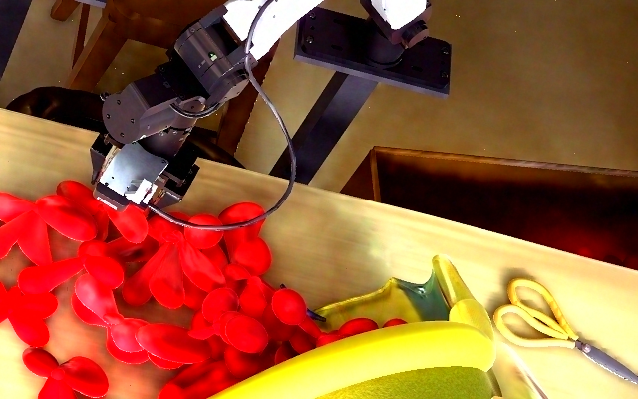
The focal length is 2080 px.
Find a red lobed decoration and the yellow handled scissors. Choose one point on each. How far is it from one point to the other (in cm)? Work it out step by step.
Red lobed decoration: pixel (93, 382), depth ≈ 231.6 cm
Yellow handled scissors: pixel (562, 328), depth ≈ 259.2 cm
Gap in the image plane ≈ 55.7 cm
Depth gap = 259.2 - 231.6 = 27.6 cm
Straight-line distance = √(gap in the image plane² + depth gap²) = √(55.7² + 27.6²) = 62.2 cm
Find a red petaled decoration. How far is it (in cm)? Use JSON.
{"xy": [157, 335], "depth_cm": 231.3}
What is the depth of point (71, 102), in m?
2.729
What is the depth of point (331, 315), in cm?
249.5
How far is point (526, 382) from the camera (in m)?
2.337
